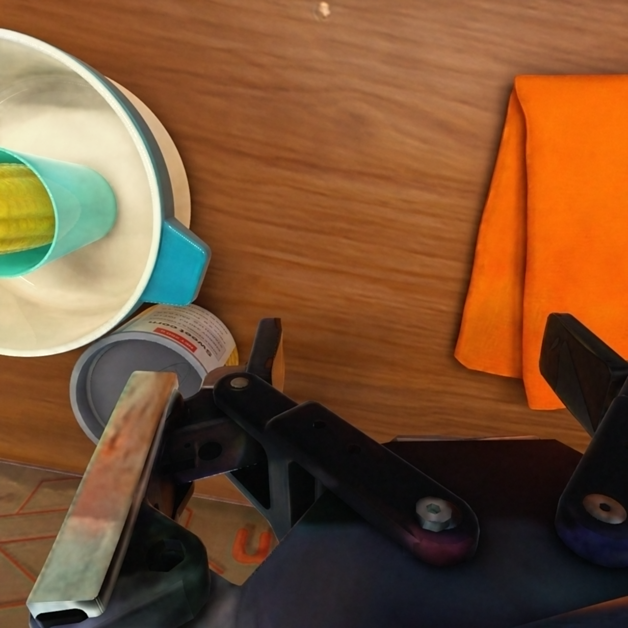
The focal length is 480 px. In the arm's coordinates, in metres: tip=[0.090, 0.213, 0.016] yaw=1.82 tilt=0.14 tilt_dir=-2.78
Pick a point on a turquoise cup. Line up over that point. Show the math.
Turquoise cup: at (91, 213)
Where the gripper would land: (382, 279)
Offset right in the picture ≈ -0.131 m
Offset up in the picture ≈ 0.038 m
Picture right, in the arm's axes = (cos(yaw), sin(yaw)) = (cos(1.82), sin(1.82)) = (-0.247, 0.969)
Picture up, in the arm's axes = (-sin(yaw), cos(yaw)) = (-0.969, -0.247)
Move = offset right × picture right + offset up × picture up = -0.131 × (-0.247, 0.969) + 0.038 × (-0.969, -0.247) = (-0.004, -0.136) m
Goal = tip + move = (0.090, 0.213) + (-0.004, -0.136) = (0.086, 0.077) m
Distance to move = √((-0.004)² + (-0.136)²) = 0.136 m
Lined up before moving (within 0.02 m)? 0.136 ≥ 0.02, so no
